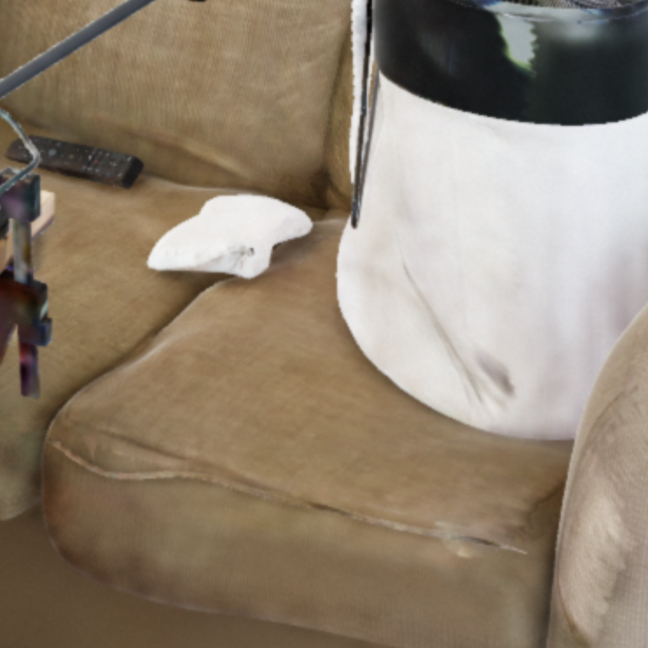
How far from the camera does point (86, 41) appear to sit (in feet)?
7.361

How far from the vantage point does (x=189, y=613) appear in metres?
2.857

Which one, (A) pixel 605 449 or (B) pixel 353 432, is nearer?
(A) pixel 605 449

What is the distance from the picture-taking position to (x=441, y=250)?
270.3 centimetres

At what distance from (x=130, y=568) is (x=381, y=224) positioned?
43.5 cm

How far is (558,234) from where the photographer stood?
2653 millimetres

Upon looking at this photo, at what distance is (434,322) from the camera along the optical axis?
9.064ft

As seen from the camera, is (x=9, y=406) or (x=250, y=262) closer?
(x=9, y=406)

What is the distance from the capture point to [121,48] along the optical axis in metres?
3.247

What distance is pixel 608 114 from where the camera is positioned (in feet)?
8.519

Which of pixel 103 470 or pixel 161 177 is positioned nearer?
pixel 103 470

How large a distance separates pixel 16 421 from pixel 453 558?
496 mm

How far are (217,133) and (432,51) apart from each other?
2.149ft

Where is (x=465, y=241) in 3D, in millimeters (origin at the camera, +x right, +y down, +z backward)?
(140, -81, -2682)

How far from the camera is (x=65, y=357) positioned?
113.15 inches

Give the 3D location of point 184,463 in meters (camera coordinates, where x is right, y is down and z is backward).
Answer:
(-0.139, 0.139, -2.698)

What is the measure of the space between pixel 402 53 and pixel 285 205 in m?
0.505
